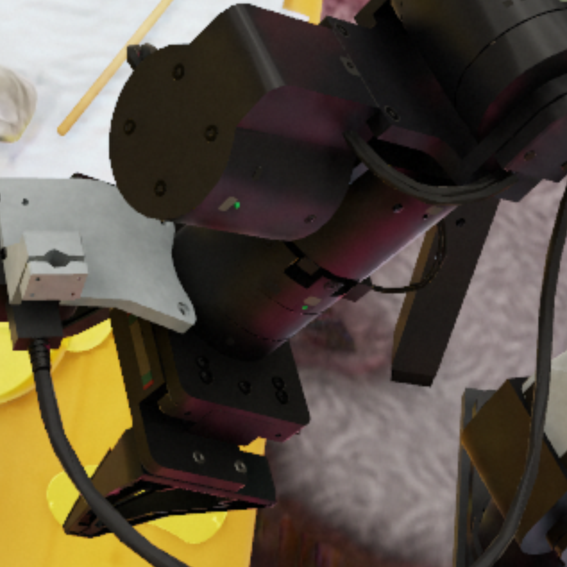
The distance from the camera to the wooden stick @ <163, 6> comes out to 130.0 cm.
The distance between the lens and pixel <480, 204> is 153.4 cm.
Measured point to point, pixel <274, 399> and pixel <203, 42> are 16.2 cm apart.
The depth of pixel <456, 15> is 62.1 cm.
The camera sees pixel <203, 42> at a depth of 59.9 cm.
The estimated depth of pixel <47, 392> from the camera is 64.9 cm.
